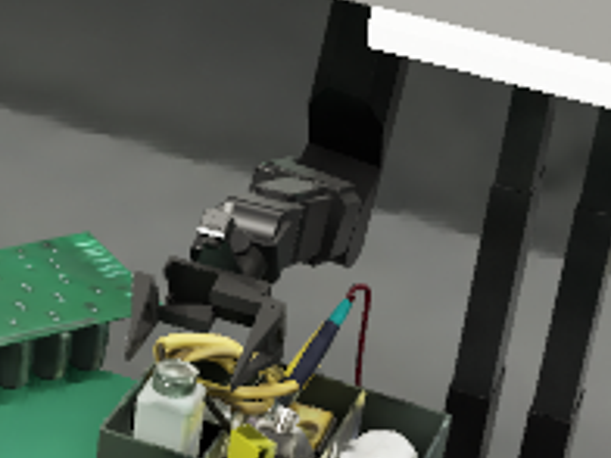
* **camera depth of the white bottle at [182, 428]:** 2.14 m
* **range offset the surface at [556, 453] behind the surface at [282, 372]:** 0.35 m
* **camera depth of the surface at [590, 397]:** 3.80 m
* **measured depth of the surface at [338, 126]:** 2.44 m
